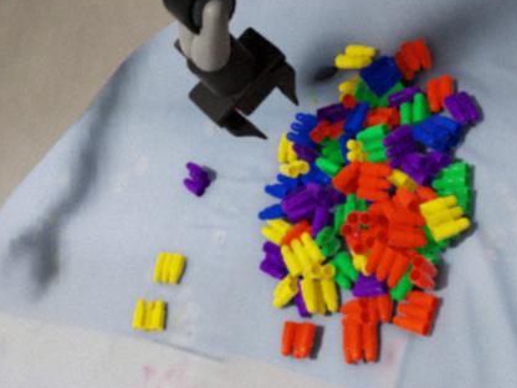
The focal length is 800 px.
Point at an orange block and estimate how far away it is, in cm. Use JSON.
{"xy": [359, 245], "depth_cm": 86.9}
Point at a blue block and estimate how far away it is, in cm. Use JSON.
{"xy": [425, 129], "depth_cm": 87.5}
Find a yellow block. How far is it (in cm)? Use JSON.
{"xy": [300, 258], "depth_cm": 91.3}
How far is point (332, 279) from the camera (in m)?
0.90
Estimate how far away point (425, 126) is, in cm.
88.4
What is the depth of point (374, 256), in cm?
84.0
